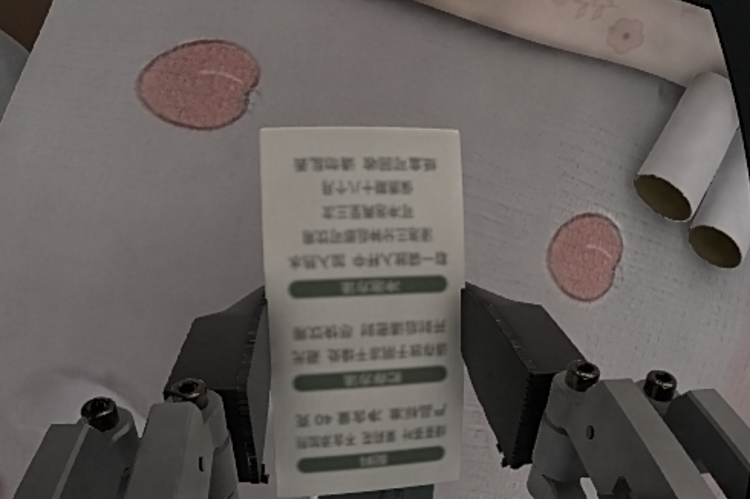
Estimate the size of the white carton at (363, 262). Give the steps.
Real span: about 8.7 cm
Opposite edges: (359, 127), (372, 491)
Span in the image = sqrt((372 - 359)^2 + (491 - 127)^2) = 364 px
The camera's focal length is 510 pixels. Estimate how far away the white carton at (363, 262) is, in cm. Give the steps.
Depth = focal length * real span / span in the image = 510 * 8.7 / 364 = 12.2 cm
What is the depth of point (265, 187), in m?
0.11
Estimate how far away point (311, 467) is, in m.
0.12
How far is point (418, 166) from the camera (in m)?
0.11
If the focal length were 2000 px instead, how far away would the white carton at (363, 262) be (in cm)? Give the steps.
Depth = focal length * real span / span in the image = 2000 * 8.7 / 364 = 47.8 cm
